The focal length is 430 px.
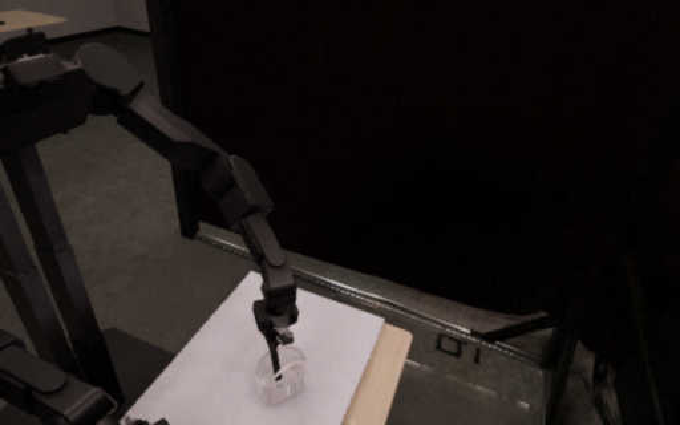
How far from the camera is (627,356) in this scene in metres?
1.970

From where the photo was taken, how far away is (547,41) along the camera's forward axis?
5.078 ft

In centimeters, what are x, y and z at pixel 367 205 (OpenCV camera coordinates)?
(13.6, -3.7, 213.8)

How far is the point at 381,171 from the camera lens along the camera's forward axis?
2.007m

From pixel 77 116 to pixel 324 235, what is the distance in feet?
5.035

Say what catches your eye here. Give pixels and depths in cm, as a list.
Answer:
- white slatted basket (267, 381): 116.2 cm

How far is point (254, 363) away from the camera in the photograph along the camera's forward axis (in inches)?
47.70

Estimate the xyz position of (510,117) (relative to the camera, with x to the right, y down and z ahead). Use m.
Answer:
(0.688, -0.383, 1.725)

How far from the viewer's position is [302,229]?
2.352 meters

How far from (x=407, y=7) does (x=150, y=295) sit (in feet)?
6.042

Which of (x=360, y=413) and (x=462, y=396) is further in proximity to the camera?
(x=462, y=396)

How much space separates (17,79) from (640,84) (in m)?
1.825

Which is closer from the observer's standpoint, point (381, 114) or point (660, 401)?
point (660, 401)

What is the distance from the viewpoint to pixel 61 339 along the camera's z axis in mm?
1158

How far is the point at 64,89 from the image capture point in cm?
83.6

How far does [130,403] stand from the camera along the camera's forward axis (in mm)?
1486

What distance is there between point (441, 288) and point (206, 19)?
67.91 inches

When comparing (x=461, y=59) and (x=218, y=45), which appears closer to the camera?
(x=461, y=59)
